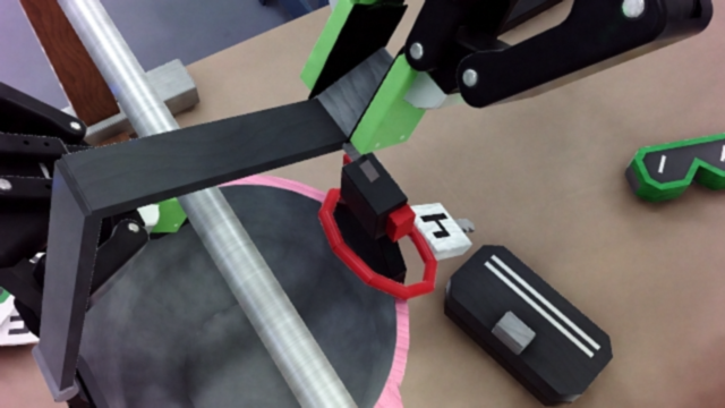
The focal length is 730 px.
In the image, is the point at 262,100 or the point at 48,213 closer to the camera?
the point at 48,213

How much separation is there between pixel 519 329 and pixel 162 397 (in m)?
0.217

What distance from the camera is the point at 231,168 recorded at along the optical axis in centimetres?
21.3

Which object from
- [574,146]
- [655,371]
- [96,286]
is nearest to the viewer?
[96,286]

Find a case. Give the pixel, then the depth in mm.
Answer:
(531, 328), 473 mm

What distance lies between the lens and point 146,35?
174.1cm

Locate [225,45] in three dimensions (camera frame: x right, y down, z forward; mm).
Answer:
(-325, -377, 1739)

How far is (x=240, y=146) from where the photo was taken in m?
0.219

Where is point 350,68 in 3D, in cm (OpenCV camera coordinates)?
(-0.4, -4.5, 24.5)

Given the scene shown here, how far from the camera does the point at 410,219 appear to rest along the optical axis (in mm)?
303

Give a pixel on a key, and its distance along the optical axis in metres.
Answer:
(443, 231), 0.401 metres

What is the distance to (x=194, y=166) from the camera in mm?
208

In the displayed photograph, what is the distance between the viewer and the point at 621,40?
0.161m

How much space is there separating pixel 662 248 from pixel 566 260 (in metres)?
0.074

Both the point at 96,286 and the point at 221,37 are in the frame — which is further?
the point at 221,37

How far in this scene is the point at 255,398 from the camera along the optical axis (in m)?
0.396

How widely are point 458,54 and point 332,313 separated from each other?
0.761 ft

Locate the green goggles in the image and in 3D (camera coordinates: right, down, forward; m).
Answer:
[665,175], at (0.228, -0.022, 0.548)

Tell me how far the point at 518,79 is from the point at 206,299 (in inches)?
10.87

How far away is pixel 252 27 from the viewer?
1770 millimetres
